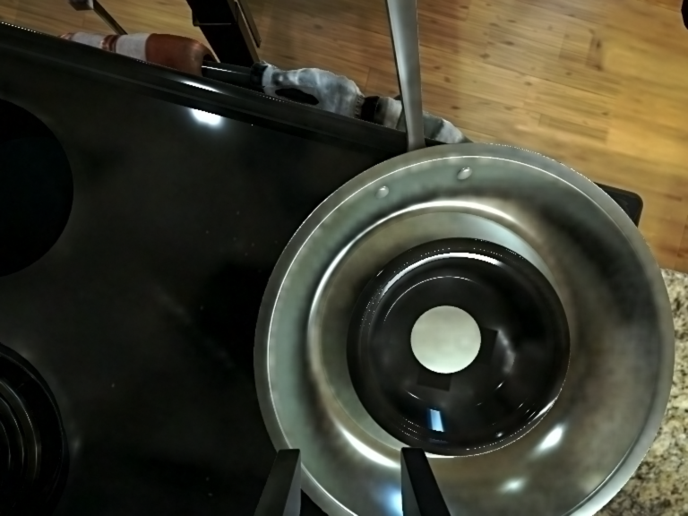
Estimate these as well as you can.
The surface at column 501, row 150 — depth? approximately 19.9 cm
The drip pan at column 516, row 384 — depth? approximately 23.2 cm
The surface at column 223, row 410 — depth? approximately 25.4 cm
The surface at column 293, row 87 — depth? approximately 31.3 cm
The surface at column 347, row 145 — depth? approximately 25.4 cm
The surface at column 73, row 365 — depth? approximately 24.7 cm
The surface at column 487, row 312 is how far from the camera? approximately 24.2 cm
